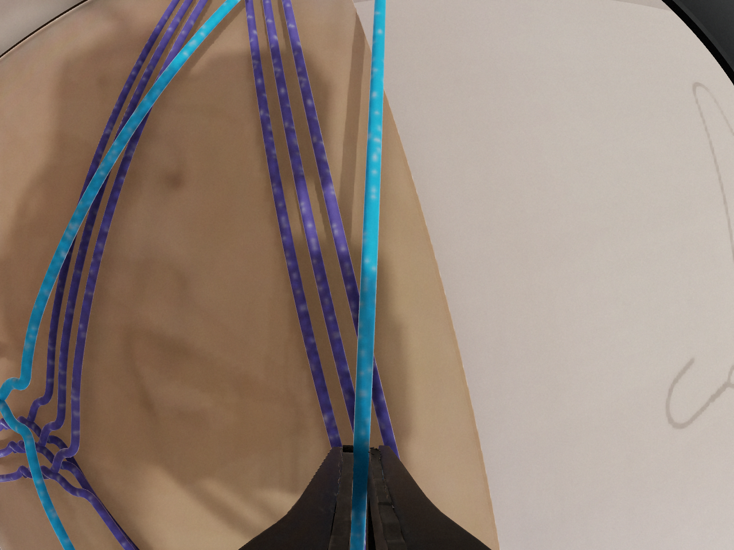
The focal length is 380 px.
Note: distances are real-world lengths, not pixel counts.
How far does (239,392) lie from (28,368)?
75 mm

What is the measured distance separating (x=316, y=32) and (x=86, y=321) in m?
0.136

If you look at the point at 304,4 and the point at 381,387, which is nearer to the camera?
the point at 381,387

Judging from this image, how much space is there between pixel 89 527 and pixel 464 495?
0.491 ft

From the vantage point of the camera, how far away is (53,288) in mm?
115

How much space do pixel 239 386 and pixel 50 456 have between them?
91 mm

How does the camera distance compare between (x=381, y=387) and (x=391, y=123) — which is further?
(x=391, y=123)

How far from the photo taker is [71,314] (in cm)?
10.8

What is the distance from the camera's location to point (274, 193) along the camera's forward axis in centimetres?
11.6

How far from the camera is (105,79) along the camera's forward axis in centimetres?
12.7

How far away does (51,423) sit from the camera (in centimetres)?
10.2

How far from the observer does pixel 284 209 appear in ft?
0.380

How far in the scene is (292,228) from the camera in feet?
0.388

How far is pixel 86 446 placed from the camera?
0.354ft

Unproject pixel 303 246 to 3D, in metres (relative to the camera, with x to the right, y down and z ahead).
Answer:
(-0.020, -0.009, 0.118)

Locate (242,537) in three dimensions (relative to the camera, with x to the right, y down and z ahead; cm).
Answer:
(-4.3, 9.0, 10.5)
